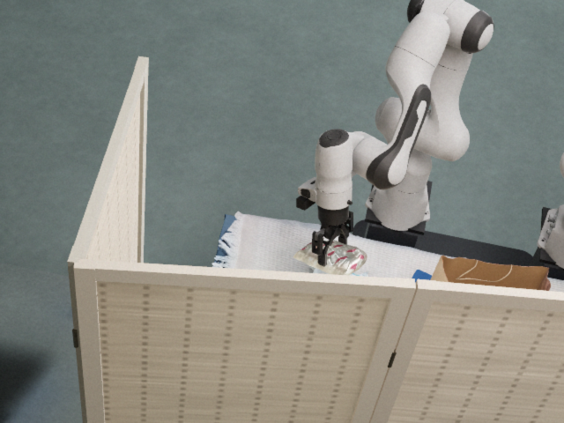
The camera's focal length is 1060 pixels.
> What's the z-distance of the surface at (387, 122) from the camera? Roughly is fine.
About 2.8m from the camera.
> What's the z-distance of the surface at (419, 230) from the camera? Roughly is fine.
About 3.0m from the camera.
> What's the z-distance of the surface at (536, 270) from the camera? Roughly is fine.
About 2.6m from the camera.
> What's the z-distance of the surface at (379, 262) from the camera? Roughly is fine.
About 2.9m from the camera.
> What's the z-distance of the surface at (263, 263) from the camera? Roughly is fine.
About 2.9m from the camera.
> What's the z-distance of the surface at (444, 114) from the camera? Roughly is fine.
About 2.7m from the camera.
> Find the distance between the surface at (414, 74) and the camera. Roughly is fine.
Close to 2.5m.
